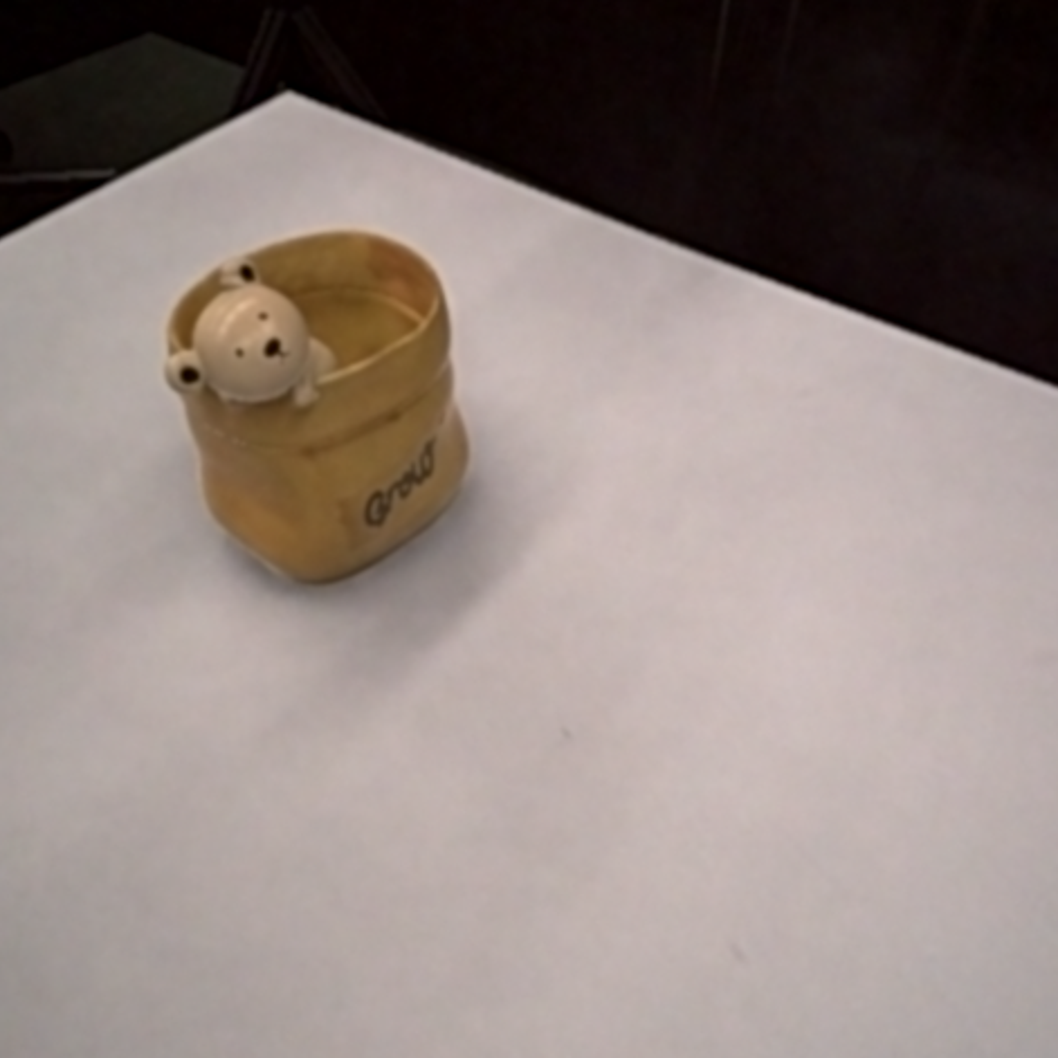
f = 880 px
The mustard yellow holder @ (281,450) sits 0.24 metres from the camera.
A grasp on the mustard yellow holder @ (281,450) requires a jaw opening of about 0.08 metres.
